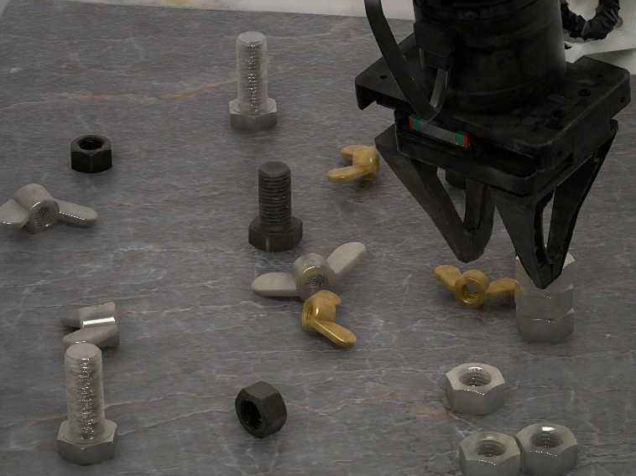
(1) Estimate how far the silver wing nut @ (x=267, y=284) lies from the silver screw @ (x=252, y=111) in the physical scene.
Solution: 0.6 feet.
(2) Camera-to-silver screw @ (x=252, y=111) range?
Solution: 5.1 feet.
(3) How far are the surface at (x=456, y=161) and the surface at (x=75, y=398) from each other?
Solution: 0.6 feet.
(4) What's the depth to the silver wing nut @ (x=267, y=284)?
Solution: 4.6 feet.
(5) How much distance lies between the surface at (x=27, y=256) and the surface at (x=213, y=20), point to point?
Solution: 0.9 feet.
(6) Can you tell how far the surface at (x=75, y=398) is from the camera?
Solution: 4.2 feet.
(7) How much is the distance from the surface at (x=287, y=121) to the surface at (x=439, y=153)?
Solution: 1.1 feet.
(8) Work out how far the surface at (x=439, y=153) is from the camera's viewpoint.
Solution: 4.1 feet.
